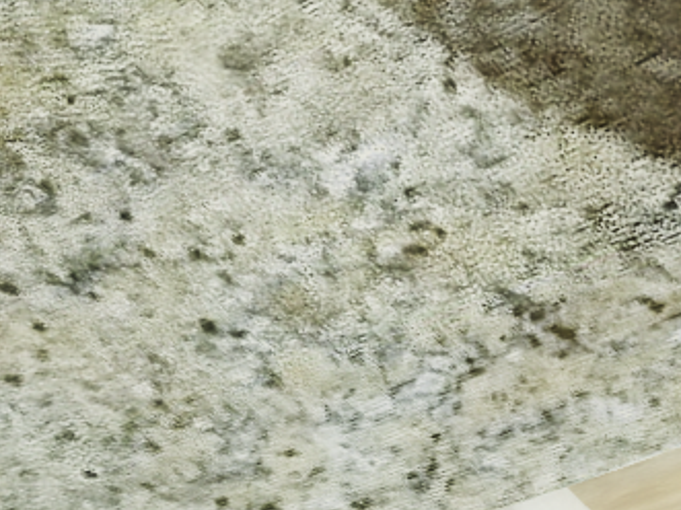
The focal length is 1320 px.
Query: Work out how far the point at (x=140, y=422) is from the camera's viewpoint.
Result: 505 mm
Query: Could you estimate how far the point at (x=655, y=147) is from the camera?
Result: 386 mm
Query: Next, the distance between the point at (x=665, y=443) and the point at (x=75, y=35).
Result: 261 mm
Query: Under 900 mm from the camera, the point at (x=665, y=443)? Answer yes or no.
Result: yes
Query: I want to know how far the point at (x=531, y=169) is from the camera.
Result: 397 mm
